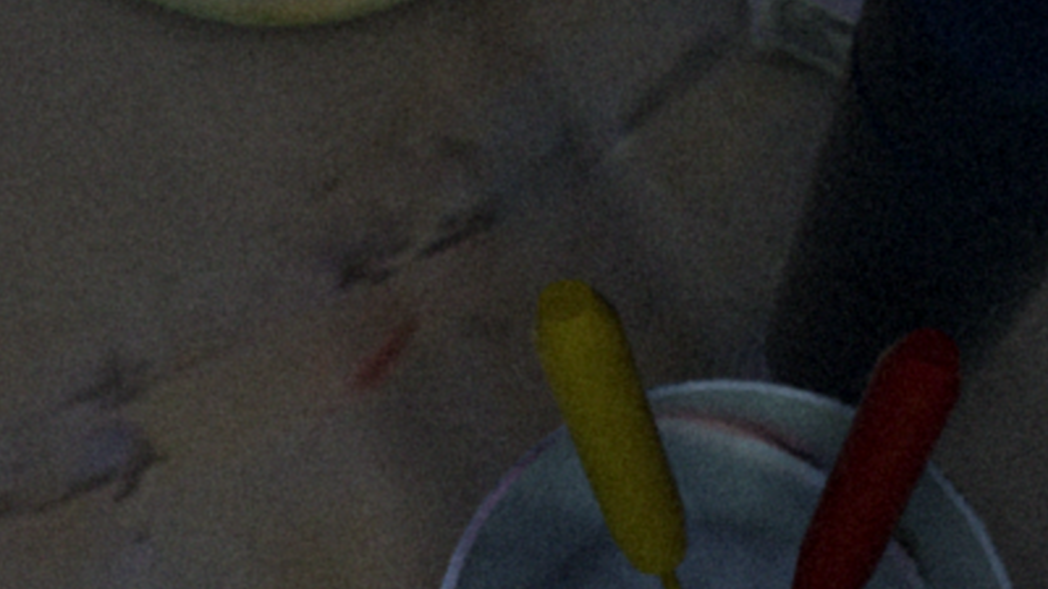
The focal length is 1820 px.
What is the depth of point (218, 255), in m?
0.502
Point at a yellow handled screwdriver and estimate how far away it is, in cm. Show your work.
Pixel: (619, 475)
Edge pixels: (600, 509), (675, 479)
Span in the image = √((675 − 600)² + (509 − 479)²) = 81 px
True span ≈ 1.7 cm
Depth = focal length × true span ÷ span in the image = 1820 × 1.7 ÷ 81 = 38.2 cm
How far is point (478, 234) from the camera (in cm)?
50.6
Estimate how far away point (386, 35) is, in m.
0.519
